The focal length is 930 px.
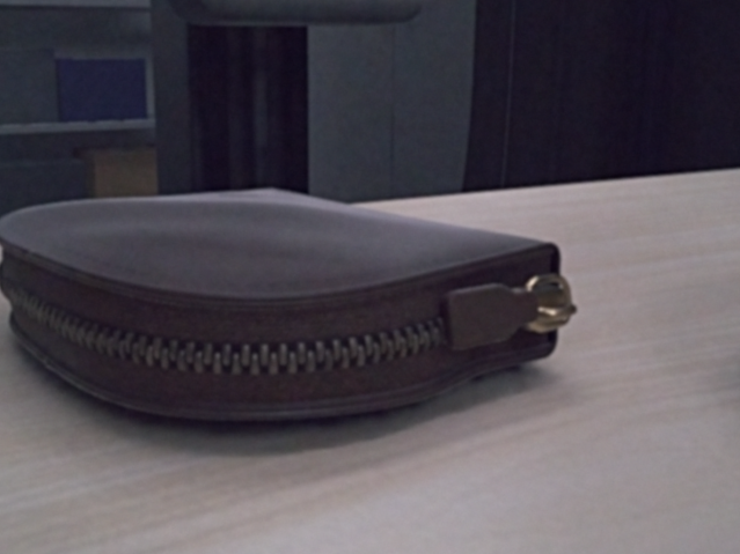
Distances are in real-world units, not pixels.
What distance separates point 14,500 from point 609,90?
1872 mm

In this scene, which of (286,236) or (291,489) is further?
(286,236)

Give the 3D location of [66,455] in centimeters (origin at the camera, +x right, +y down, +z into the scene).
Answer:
(-4.7, 2.8, 14.3)

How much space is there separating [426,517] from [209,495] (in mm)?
31

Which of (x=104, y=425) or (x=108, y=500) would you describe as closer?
(x=108, y=500)

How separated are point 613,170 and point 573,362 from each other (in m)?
1.804

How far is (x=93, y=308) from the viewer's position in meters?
0.148

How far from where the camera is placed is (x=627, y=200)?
397 mm

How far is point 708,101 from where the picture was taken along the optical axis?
1871mm

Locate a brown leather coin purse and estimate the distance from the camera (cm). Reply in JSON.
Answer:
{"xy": [169, 296], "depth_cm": 13.7}

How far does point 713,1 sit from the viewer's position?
71.90 inches

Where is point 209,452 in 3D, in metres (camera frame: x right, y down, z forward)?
(-0.025, 0.028, 0.145)

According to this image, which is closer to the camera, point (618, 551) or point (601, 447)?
point (618, 551)

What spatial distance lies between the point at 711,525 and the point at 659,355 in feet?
0.238

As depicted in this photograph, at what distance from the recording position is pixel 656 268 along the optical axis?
273mm

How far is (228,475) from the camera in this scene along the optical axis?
137 mm

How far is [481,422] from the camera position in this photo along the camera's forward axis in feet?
0.521

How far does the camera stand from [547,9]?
178.9 cm
